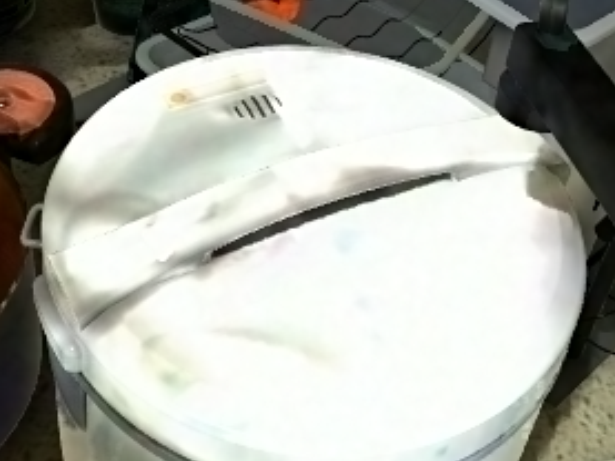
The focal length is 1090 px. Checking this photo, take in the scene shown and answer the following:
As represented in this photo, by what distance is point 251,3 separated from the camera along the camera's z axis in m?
0.90

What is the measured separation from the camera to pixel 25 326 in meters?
0.66

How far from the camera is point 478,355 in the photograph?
469mm

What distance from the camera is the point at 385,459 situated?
0.45 meters

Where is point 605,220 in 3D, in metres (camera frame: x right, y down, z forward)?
(0.180, -0.006, 0.651)

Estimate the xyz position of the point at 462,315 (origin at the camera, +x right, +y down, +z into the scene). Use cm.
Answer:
(6.9, 3.7, 48.2)

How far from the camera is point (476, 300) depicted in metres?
0.49

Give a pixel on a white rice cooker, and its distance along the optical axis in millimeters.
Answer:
[374, 309], 480 millimeters

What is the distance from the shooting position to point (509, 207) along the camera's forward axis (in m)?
0.53

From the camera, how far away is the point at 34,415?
28.32 inches

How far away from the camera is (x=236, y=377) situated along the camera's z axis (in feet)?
1.48
